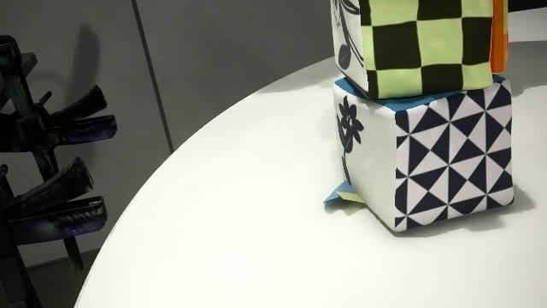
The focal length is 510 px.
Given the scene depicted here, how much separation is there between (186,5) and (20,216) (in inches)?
44.12

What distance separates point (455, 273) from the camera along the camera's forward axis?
0.890 ft

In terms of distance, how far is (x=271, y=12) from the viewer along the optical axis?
59.85 inches

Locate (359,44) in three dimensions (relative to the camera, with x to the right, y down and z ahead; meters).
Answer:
(0.045, -0.058, 0.272)

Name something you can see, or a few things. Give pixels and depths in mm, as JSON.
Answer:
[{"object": "white patterned block", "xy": [410, 163], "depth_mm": 285}]

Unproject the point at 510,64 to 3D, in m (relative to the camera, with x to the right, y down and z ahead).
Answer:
(0.253, -0.095, 0.548)

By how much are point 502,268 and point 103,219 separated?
32.9 centimetres

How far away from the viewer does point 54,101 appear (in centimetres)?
147.0

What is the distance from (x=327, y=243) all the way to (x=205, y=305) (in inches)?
3.23

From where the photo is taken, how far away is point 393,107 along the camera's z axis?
0.901ft

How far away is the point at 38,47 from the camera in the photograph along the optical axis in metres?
1.405

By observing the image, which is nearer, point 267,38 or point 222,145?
point 222,145

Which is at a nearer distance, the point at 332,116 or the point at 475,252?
the point at 475,252

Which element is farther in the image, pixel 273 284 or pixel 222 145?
pixel 222 145

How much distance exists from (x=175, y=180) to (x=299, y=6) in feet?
4.008

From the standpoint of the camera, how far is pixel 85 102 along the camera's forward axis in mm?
642

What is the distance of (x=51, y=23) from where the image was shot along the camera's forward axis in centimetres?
138.9

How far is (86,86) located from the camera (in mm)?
1476
